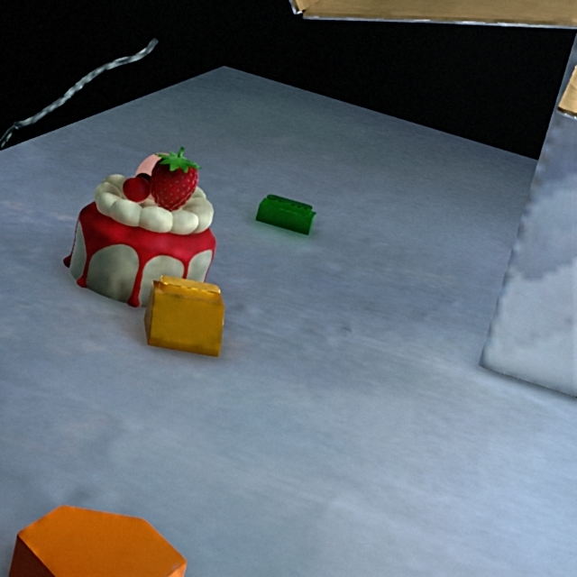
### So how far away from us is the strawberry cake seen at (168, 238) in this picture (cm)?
approx. 73.3 cm

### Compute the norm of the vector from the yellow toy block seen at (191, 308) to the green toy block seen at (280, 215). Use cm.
approx. 21.6 cm

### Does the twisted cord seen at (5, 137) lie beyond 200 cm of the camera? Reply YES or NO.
NO

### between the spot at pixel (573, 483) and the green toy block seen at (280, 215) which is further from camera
the green toy block seen at (280, 215)

